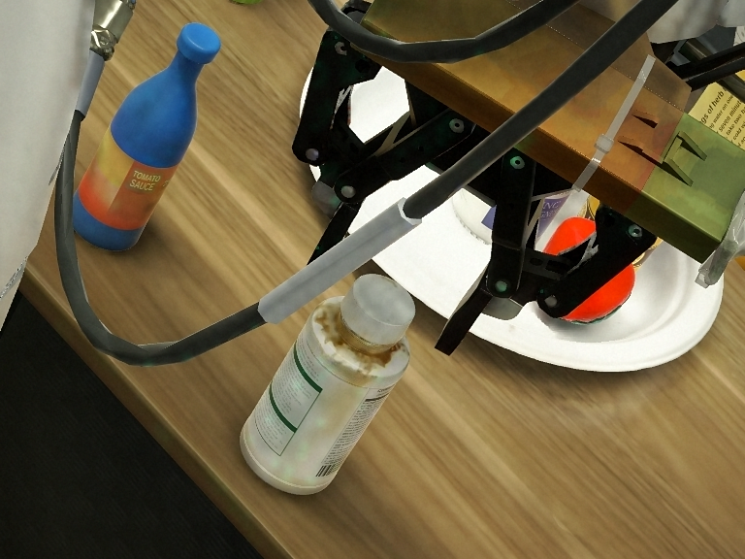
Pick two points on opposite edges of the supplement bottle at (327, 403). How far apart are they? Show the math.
Physical span ≈ 4.1 cm
Edges: (276, 371), (366, 427)
Span in the image = √((366 - 276)² + (427 - 371)²) = 106 px
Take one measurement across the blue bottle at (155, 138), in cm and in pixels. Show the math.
Physical span ≈ 3.3 cm
Edges: (113, 116), (185, 154)
Span in the image = √((185 - 113)² + (154 - 116)²) = 81 px
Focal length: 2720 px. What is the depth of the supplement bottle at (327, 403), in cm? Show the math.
Depth = focal length · physical span / span in the image = 2720 · 4.1 / 106 = 105.2 cm
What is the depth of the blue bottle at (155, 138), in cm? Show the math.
Depth = focal length · physical span / span in the image = 2720 · 3.3 / 81 = 110.8 cm
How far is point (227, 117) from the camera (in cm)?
122.4
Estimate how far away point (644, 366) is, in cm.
120.0
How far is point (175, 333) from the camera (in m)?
1.11
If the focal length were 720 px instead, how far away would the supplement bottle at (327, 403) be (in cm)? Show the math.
Depth = focal length · physical span / span in the image = 720 · 4.1 / 106 = 27.8 cm
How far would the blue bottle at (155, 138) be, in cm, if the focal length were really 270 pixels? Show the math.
Depth = focal length · physical span / span in the image = 270 · 3.3 / 81 = 11.0 cm
